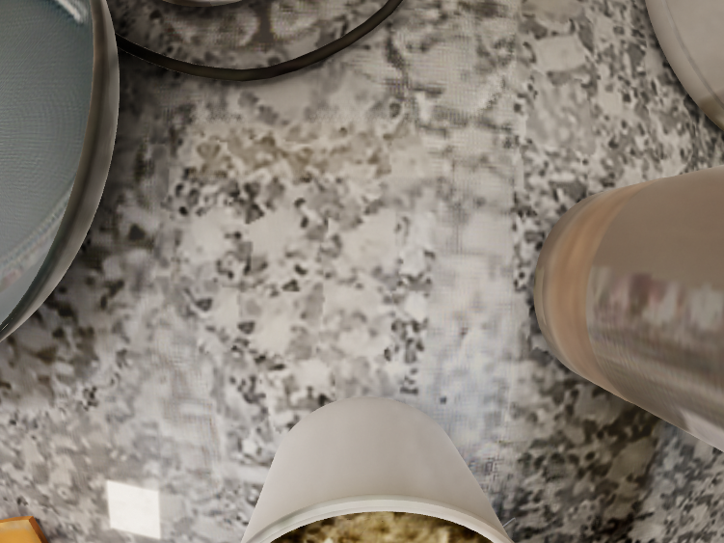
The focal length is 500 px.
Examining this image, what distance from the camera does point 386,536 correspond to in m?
0.115

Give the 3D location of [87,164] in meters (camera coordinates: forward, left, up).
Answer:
(0.126, 0.079, 0.030)

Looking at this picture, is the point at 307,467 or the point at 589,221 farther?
the point at 589,221

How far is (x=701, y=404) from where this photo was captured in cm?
8.3

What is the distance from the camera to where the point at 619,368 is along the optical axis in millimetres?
117

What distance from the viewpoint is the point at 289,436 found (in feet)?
0.534

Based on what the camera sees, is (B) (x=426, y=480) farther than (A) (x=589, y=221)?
No

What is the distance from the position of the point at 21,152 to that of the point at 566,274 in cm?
20.1

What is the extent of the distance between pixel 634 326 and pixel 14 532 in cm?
25.9

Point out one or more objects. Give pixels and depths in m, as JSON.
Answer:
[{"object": "white mate cup", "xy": [396, 451], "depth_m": 0.123}]

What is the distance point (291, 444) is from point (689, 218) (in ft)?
0.419

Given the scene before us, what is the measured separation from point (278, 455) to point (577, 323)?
102 millimetres

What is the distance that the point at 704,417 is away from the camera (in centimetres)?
8.4

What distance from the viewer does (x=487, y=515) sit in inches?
4.12

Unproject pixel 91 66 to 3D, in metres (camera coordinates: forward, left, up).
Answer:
(0.156, 0.101, 0.076)

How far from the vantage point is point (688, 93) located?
0.175 m

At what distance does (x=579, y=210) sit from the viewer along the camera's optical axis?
16.0 centimetres
